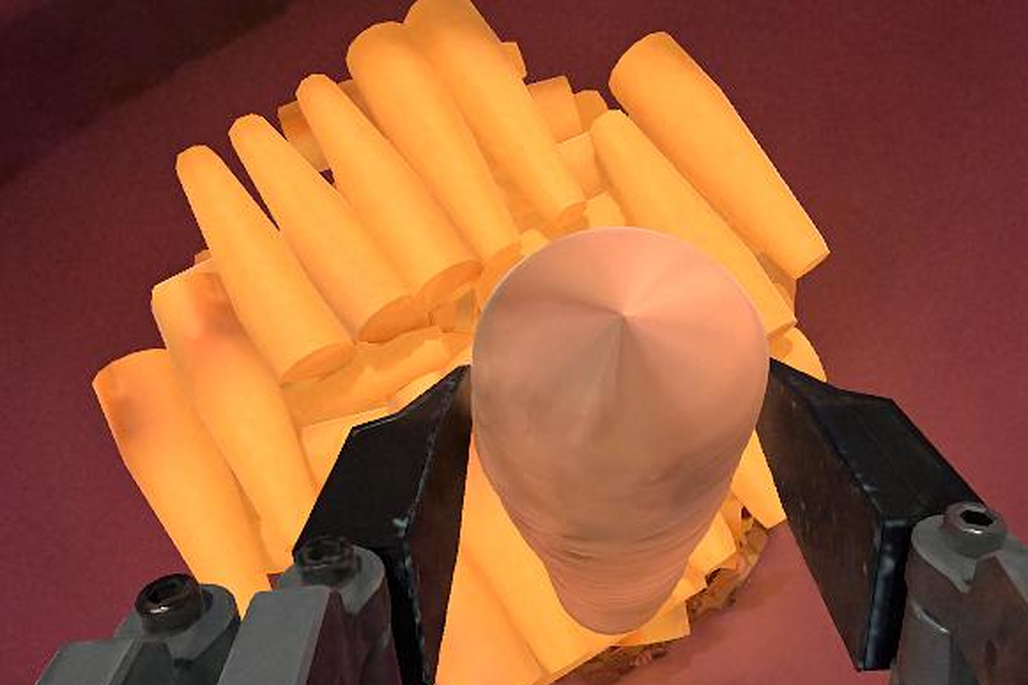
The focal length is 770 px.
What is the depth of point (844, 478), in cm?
8.6
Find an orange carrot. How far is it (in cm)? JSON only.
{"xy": [581, 402], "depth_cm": 10.4}
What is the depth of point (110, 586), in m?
0.348
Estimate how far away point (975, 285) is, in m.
0.276
